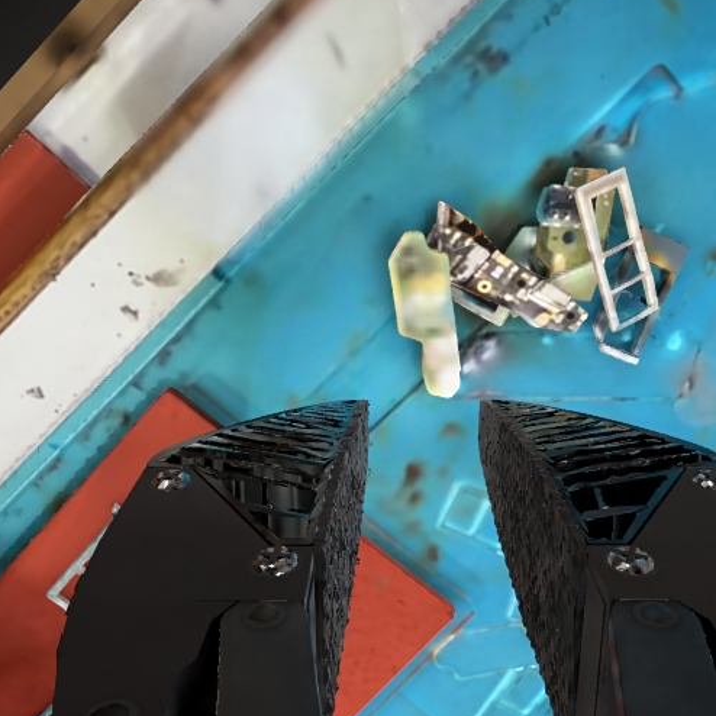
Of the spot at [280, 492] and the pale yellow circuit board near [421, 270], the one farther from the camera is the pale yellow circuit board near [421, 270].
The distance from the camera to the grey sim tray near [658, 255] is 7.7 inches.
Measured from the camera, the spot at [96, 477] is 8.1 inches away.
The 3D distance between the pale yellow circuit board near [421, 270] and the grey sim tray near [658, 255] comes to 2.4 inches.
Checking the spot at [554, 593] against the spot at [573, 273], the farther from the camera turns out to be the spot at [573, 273].
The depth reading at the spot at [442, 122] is 7.5 inches.
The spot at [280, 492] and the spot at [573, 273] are 4.7 inches apart.
